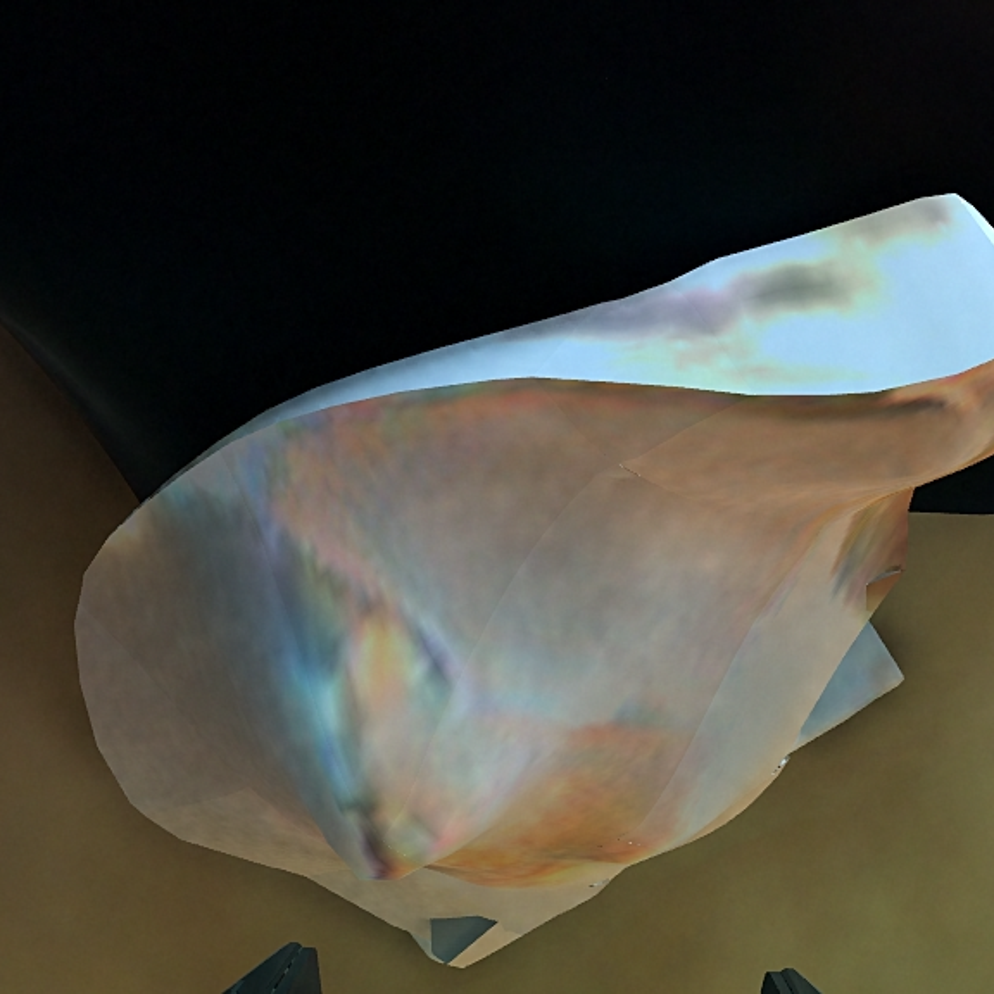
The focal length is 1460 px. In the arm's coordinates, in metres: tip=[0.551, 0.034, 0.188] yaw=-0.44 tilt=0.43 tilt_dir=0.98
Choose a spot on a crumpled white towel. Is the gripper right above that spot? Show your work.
Crumpled white towel: at (473, 534)
Spot straight below the gripper: (515, 596)
Offset right in the picture ≈ -0.008 m
Offset up in the picture ≈ 0.010 m
Picture right, in the arm's axes = (cos(yaw), sin(yaw)) = (cos(-0.44), sin(-0.44)) = (0.905, -0.426)
Picture up, in the arm's axes = (-sin(yaw), cos(yaw)) = (0.426, 0.905)
Move = offset right * picture right + offset up * picture up = -0.008 * (0.905, -0.426) + 0.010 * (0.426, 0.905) = (-0.003, 0.012) m
Target = tip + move = (0.551, 0.034) + (-0.003, 0.012) = (0.548, 0.046) m
Length of the move = sqrt((-0.003)^2 + 0.012^2) = 0.012 m
Lined up (within 0.02 m)? 0.012 < 0.02, so yes
